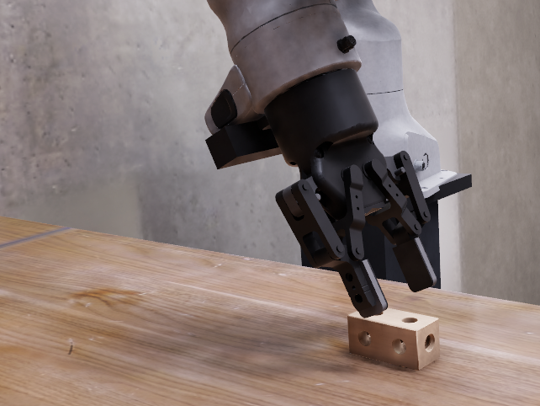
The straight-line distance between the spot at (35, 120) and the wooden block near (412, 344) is 0.910m.
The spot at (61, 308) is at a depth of 0.788m.
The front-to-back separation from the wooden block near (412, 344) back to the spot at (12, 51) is 0.706m.
